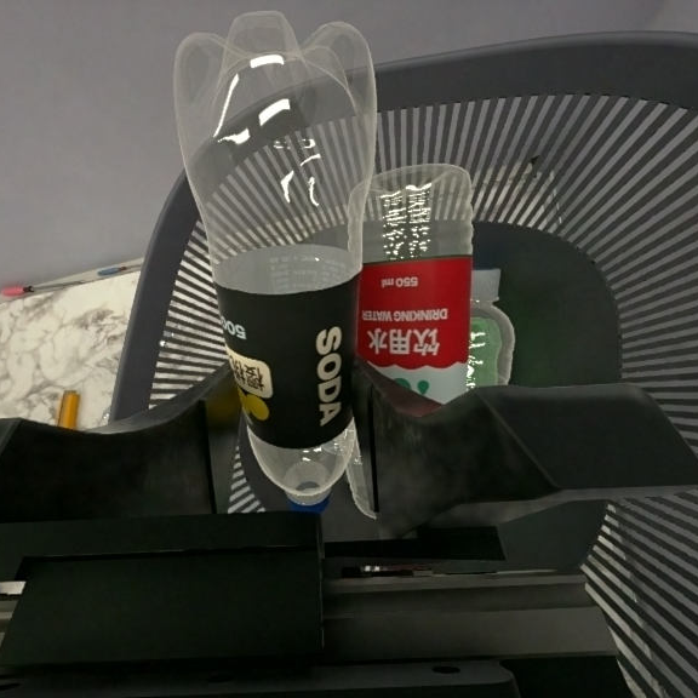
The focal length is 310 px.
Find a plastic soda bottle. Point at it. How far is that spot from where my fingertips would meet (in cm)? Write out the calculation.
Where the fingertips would meet: pixel (291, 357), depth ≈ 14.6 cm
Plastic soda bottle: pixel (305, 148), depth ≈ 7.8 cm
Forward = object depth − fingertip depth = 7.8 − 14.6 = -6.8 cm
Right of the fingertips ≈ 0.7 cm
Down from the fingertips ≈ -5.5 cm
Straight-line distance = √(forward² + right² + down²) = √((-6.8)² + 0.7² + (-5.5)²) = 8.8 cm
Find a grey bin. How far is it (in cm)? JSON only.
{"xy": [651, 68], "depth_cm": 10.3}
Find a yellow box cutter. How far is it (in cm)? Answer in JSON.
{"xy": [69, 400], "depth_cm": 54.0}
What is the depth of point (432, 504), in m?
0.061
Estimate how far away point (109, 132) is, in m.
0.320
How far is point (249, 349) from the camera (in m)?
0.118
